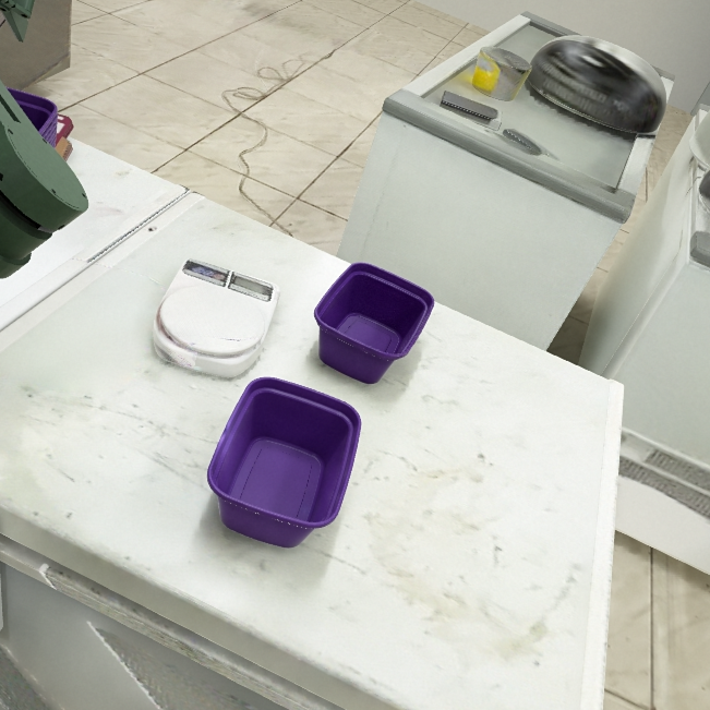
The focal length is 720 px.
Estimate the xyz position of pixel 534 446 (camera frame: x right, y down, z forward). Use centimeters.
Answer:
(22.3, 11.3, 89.4)

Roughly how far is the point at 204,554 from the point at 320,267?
0.51m

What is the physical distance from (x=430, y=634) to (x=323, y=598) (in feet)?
0.34

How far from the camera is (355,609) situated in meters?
0.66

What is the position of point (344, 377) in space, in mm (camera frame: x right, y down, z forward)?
(-13, 28, 889)

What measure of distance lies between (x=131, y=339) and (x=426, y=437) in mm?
362

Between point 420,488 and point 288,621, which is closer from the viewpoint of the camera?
point 288,621

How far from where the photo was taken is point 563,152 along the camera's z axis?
1724 mm

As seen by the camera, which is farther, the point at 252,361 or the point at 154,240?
the point at 154,240

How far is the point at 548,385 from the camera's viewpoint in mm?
997

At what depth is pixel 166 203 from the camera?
106.3 cm

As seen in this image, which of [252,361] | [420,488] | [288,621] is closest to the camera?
[288,621]

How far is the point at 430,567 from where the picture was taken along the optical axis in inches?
28.15

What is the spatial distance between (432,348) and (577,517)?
0.961ft

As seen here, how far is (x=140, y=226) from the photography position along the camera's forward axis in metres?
1.00

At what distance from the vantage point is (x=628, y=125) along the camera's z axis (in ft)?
6.22

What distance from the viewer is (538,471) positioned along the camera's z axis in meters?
0.86
